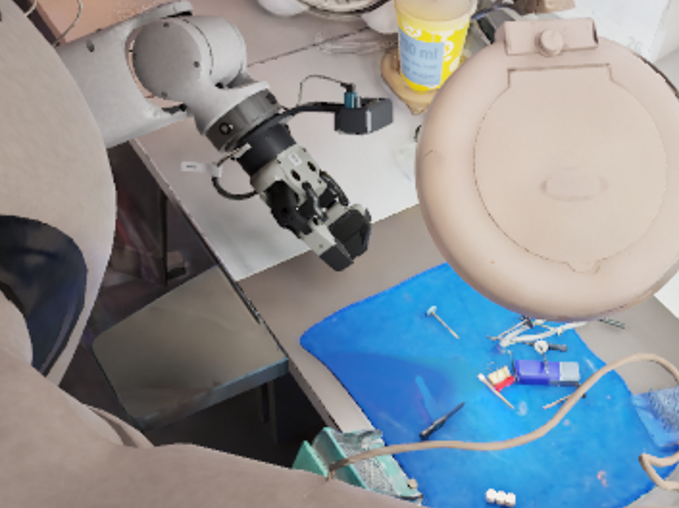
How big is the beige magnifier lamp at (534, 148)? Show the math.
Real span ≈ 22.4 cm
Edges: (455, 69), (669, 282)
Span in the image = sqrt((669 - 455)^2 + (282 - 69)^2) = 302 px
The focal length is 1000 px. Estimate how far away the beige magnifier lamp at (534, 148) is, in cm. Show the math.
Distance = focal length * real span / span in the image = 1000 * 22.4 / 302 = 74.2 cm
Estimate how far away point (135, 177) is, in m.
1.587
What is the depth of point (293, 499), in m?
0.333
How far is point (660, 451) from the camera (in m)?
0.920
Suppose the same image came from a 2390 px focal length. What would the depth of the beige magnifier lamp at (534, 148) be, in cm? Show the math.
Distance = focal length * real span / span in the image = 2390 * 22.4 / 302 = 177.3 cm
